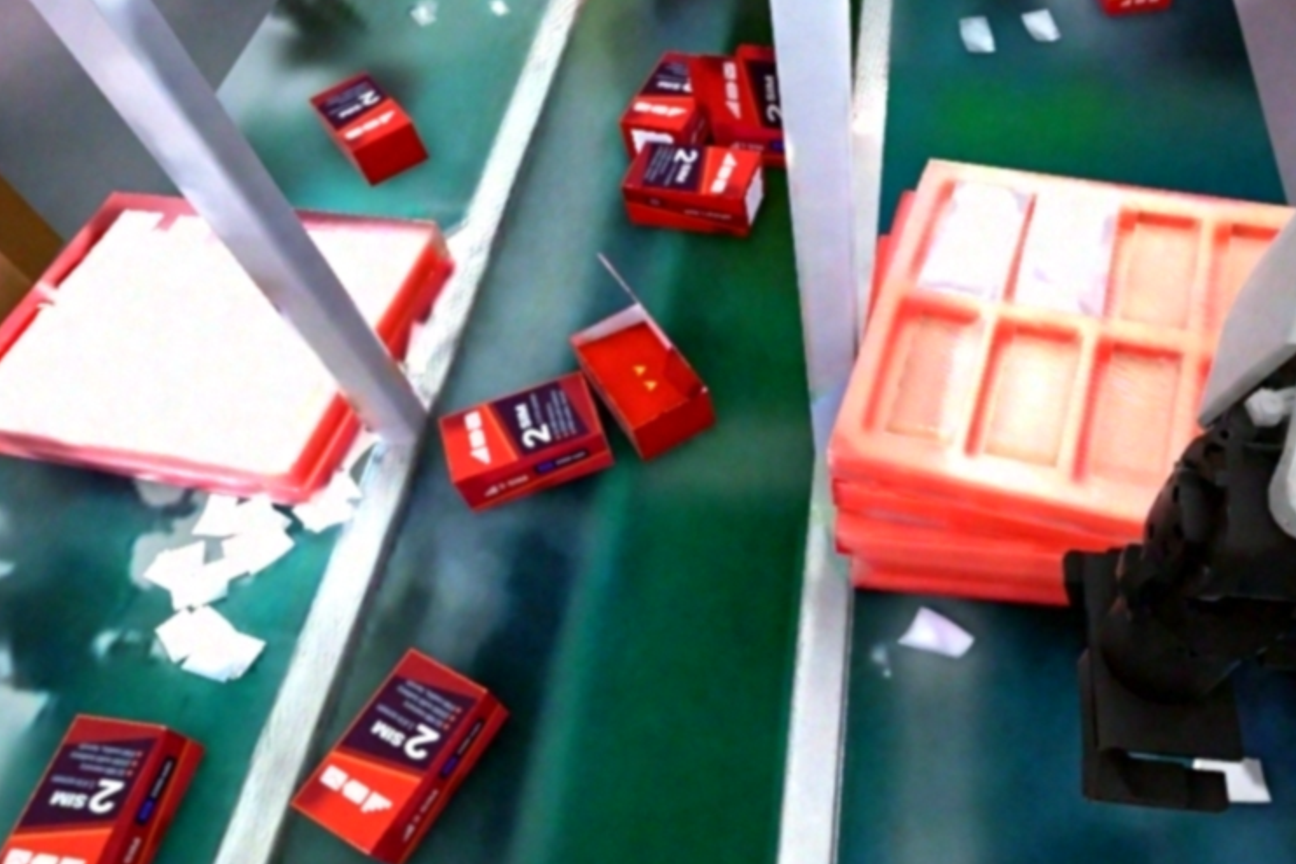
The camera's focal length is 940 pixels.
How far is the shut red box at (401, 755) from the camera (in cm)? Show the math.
Real size ≈ 9.5 cm
Edge pixels: (354, 722), (453, 792)
Size in the image = sqrt((453 - 354)^2 + (792 - 722)^2) = 121 px
Distance = focal length * real size / size in the image = 940 * 9.5 / 121 = 73.8 cm
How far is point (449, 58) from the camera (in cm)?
129.9
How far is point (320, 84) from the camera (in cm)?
129.4
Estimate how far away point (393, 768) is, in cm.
71.9
